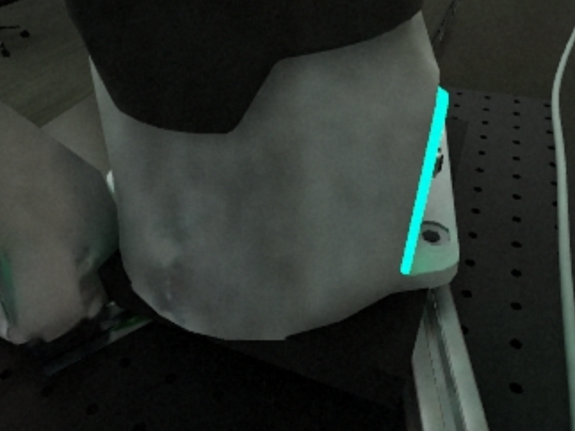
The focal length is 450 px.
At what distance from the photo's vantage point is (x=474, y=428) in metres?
0.162

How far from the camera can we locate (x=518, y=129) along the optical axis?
382 millimetres

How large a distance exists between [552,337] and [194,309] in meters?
0.179

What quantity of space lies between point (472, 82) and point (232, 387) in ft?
1.372

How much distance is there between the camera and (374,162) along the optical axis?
0.486ft

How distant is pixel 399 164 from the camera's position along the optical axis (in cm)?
15.2

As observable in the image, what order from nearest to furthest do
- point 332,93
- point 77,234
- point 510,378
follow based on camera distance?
1. point 332,93
2. point 77,234
3. point 510,378

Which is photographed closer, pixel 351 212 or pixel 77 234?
pixel 351 212

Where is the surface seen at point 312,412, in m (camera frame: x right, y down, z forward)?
(0.011, 0.088, 0.194)

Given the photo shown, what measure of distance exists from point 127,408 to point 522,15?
0.710 meters

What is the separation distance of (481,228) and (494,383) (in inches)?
4.38

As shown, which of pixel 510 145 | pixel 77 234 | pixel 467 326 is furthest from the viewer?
pixel 510 145

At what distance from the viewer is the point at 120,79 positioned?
0.424ft

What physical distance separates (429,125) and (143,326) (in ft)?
0.563

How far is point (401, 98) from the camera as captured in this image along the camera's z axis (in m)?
0.141

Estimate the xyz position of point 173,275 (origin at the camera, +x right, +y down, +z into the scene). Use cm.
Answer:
(-4.3, 2.3, 16.8)

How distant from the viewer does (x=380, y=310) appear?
0.596ft

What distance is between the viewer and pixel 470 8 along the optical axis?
0.679 meters

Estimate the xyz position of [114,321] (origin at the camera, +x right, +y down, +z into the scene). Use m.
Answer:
(-0.088, 0.054, 0.224)

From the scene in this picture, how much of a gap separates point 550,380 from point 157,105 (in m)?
0.207

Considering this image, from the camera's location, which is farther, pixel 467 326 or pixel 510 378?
pixel 467 326

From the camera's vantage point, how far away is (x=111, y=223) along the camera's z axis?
7.93 inches

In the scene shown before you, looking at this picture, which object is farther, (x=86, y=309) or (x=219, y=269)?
(x=86, y=309)
